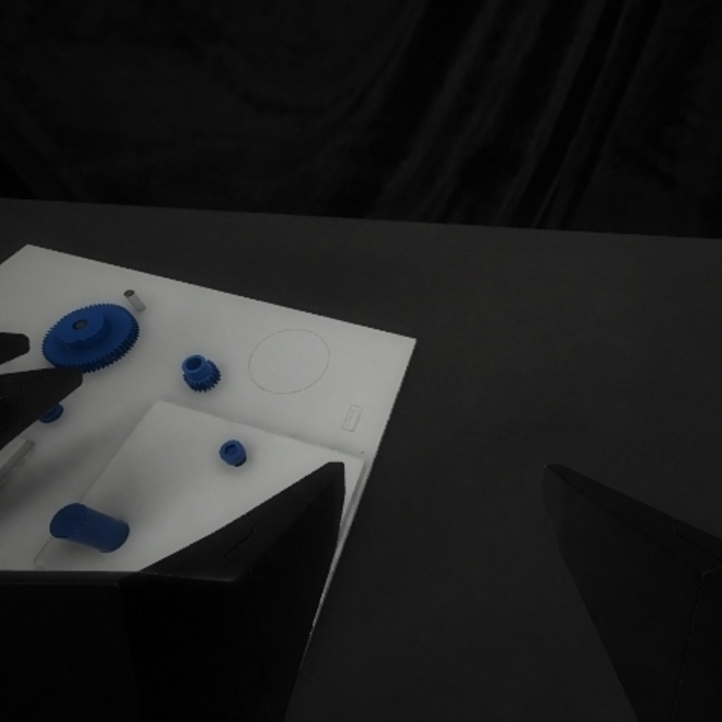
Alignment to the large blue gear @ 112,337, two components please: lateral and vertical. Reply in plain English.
0.236 m to the left and 0.004 m up, then it's aligned.

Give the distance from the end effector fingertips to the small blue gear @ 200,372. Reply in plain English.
It measures 0.231 m.

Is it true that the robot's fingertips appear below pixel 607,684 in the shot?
No.

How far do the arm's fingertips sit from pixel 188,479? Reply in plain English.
approx 0.197 m

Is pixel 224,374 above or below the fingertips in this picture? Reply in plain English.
In the picture, pixel 224,374 is above the fingertips.

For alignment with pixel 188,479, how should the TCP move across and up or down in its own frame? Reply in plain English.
The alignment correction needed for pixel 188,479 in gripper coordinates is 0.143 m to the left and 0.068 m down.

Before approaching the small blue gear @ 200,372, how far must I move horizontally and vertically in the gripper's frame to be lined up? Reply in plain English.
The sideways and vertical offset from the gripper's axis to the small blue gear @ 200,372 is 0.155 m to the left and 0.015 m down.

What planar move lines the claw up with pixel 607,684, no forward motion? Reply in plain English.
Translate 0.093 m to the right and 0.153 m down.

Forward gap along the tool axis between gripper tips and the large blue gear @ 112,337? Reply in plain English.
Something like 0.202 m.

